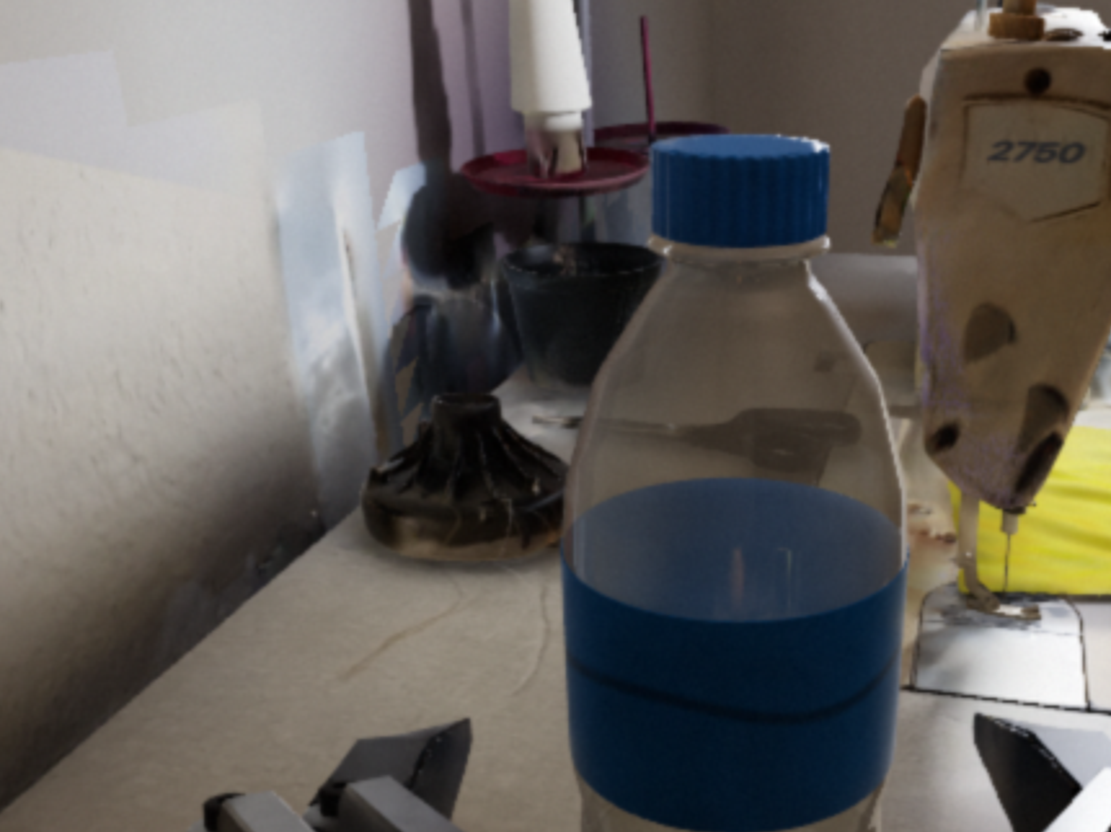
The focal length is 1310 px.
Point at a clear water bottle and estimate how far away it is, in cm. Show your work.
Location: (750, 724)
Endpoints: (561, 547), (908, 547)
Apparent span = 908 - 561 = 347 px
True span ~ 6.1 cm
Depth = focal length * true span / apparent span = 1310 * 6.1 / 347 = 23.0 cm
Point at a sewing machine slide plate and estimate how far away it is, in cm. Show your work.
Location: (1029, 665)
Endpoints: (917, 656), (1082, 674)
Apparent span = sqrt((1082 - 917)**2 + (674 - 656)**2) = 166 px
True span ~ 6.4 cm
Depth = focal length * true span / apparent span = 1310 * 6.4 / 166 = 50.5 cm
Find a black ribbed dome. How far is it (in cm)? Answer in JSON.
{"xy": [427, 492], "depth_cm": 59.7}
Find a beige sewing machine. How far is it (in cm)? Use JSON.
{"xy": [1078, 153], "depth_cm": 45.2}
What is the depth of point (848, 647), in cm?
22.5
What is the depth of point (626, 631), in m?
0.224
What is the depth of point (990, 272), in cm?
47.5
